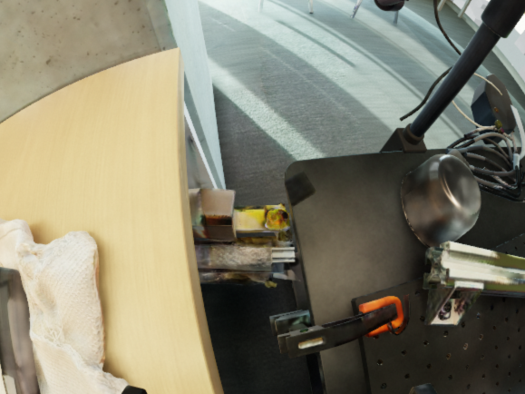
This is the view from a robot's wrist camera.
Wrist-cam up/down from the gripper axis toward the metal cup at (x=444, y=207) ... Up
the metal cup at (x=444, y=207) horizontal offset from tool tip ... 14.7 cm right
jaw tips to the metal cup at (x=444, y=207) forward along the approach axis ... 12.4 cm
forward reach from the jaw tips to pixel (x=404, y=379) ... 8.6 cm
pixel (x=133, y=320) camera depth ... 19.7 cm
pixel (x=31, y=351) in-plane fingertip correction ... 26.0 cm left, 9.6 cm down
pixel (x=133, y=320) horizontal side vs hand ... Left
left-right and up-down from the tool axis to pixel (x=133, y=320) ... 13.1 cm left, 5.5 cm down
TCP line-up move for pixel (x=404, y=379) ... 11.8 cm right, 10.6 cm down
